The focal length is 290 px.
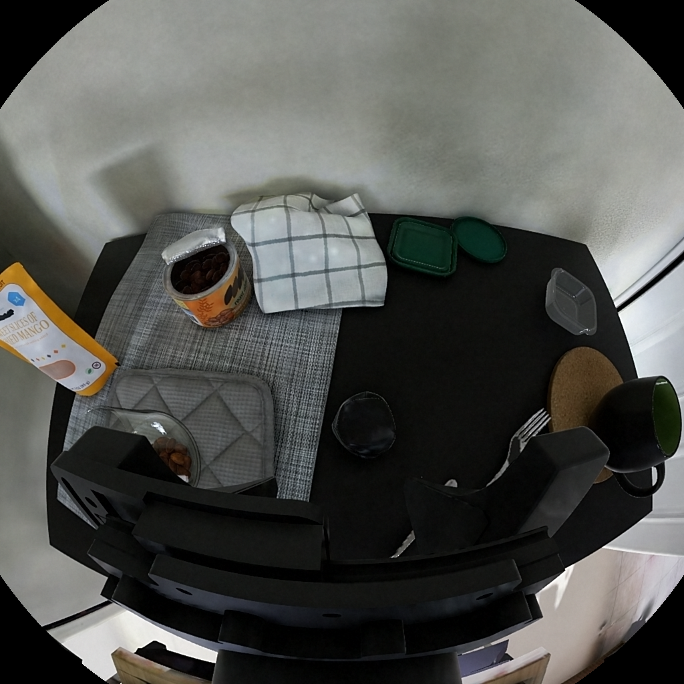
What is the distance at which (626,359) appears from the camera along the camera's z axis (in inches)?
11.63

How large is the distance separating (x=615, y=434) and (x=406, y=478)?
248 millimetres

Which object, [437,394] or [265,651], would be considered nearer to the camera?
[265,651]

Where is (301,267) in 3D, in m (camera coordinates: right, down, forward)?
(-0.043, -0.079, 0.294)

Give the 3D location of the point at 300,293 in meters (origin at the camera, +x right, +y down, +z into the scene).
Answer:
(-0.044, -0.052, 0.300)

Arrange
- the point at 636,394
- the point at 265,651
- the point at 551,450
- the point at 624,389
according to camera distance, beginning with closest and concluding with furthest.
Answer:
the point at 265,651 → the point at 551,450 → the point at 636,394 → the point at 624,389

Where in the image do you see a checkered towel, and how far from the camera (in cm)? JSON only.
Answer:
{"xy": [319, 248], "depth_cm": 28.6}

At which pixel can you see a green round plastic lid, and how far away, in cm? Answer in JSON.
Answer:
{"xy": [494, 246], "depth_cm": 36.0}

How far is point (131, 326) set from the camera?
0.30 m

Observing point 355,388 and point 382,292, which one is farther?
point 382,292

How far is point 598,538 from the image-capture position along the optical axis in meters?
0.20

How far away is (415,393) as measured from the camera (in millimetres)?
276

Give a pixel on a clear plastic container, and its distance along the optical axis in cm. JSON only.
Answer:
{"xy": [573, 315], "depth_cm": 31.9}

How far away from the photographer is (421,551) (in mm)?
105

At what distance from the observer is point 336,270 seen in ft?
0.99

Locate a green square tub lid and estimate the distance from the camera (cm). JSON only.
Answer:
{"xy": [414, 235], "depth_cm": 35.6}

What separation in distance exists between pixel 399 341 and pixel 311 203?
193 mm

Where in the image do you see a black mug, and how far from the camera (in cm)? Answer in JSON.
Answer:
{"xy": [635, 438], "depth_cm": 15.9}

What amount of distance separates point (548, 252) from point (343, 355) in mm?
385

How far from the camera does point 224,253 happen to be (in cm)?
28.9

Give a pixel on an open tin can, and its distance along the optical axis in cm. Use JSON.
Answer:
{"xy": [200, 308], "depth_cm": 25.9}

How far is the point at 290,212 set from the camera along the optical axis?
26.9 centimetres

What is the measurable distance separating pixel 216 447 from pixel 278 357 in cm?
11.1
